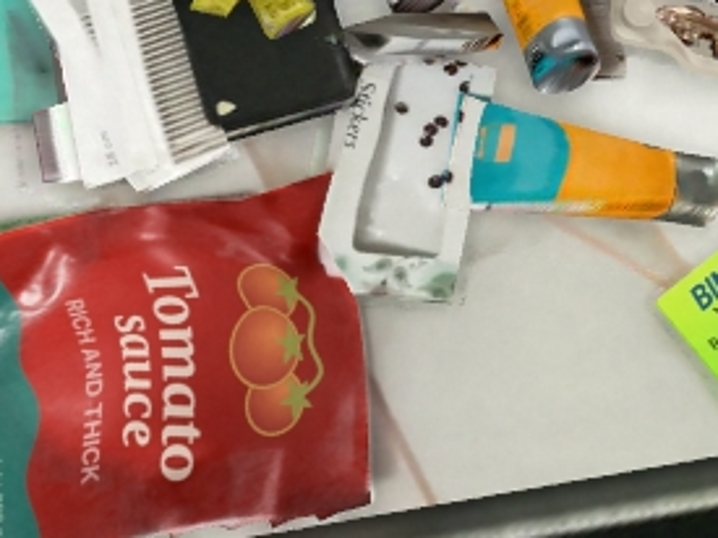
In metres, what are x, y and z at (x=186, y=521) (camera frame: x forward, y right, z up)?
(0.567, -0.078, -0.115)

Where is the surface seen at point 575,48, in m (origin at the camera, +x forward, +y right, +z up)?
(0.619, 0.111, 0.113)

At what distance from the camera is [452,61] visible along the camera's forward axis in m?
0.651

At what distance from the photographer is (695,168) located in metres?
0.615

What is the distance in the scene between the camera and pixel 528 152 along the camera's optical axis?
62.8cm

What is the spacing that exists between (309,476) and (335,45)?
0.728 feet

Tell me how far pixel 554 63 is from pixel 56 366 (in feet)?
0.939

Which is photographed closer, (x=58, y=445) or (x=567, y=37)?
(x=58, y=445)

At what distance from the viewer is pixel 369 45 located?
2.100 feet

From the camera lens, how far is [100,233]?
1.981 ft

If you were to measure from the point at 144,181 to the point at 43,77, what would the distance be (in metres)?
0.077

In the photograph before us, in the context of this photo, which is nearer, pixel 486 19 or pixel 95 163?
pixel 95 163

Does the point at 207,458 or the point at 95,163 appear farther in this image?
the point at 95,163

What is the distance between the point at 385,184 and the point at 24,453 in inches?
8.50

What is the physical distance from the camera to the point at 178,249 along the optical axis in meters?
0.599

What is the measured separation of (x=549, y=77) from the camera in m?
0.630

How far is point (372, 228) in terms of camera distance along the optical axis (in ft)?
2.025
